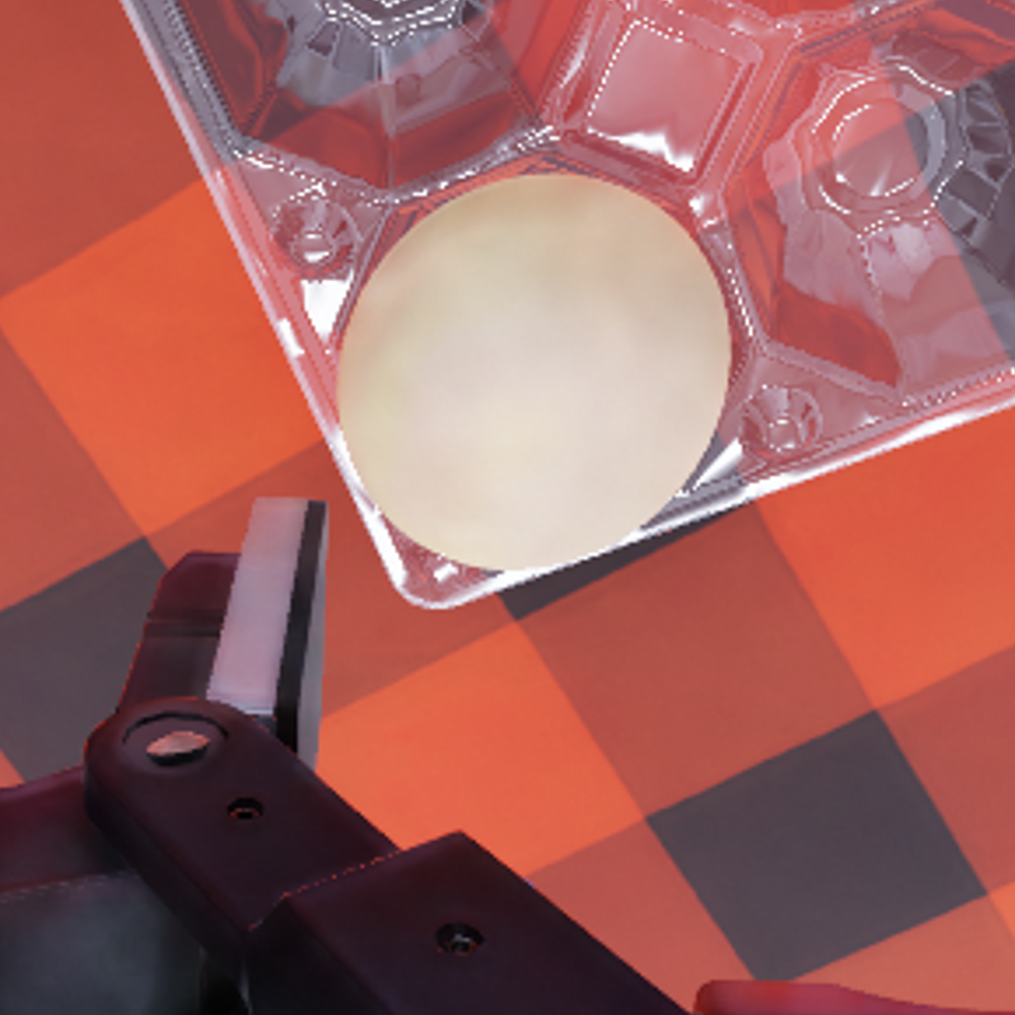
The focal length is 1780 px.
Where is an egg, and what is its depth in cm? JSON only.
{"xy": [495, 439], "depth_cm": 18.3}
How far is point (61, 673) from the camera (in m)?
0.27
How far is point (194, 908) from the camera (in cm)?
10.2
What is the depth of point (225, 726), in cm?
11.7
